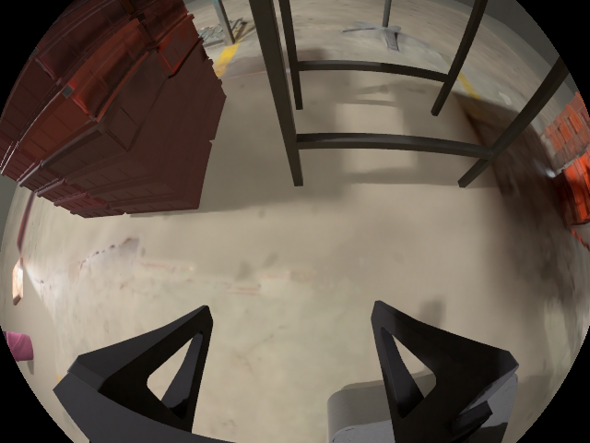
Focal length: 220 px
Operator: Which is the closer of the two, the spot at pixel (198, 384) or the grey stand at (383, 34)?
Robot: The spot at pixel (198, 384) sits closer.
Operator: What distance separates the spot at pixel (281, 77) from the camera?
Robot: 319 mm.
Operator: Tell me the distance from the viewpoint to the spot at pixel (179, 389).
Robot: Roughly 69 mm.
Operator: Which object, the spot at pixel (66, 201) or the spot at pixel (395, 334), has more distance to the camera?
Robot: The spot at pixel (66, 201) is farther.
